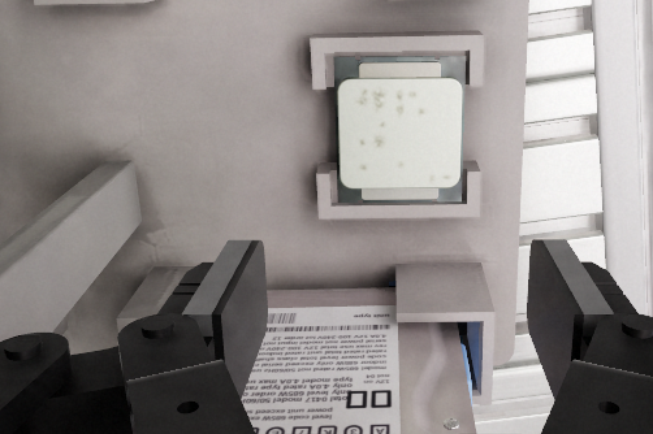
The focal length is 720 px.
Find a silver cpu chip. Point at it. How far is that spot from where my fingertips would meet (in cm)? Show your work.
Where the fingertips would meet: at (396, 285), depth: about 15.6 cm
Silver cpu chip: at (398, 133), depth: about 25.0 cm
Forward = object depth - fingertip depth = 25.0 - 15.6 = 9.4 cm
Right of the fingertips: about 0.1 cm
Down from the fingertips: about -3.9 cm
Straight-line distance = sqrt(forward^2 + right^2 + down^2) = sqrt(9.4^2 + 0.1^2 + (-3.9)^2) = 10.2 cm
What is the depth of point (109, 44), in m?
0.255
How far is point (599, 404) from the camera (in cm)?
8.5
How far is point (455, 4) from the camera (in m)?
0.251
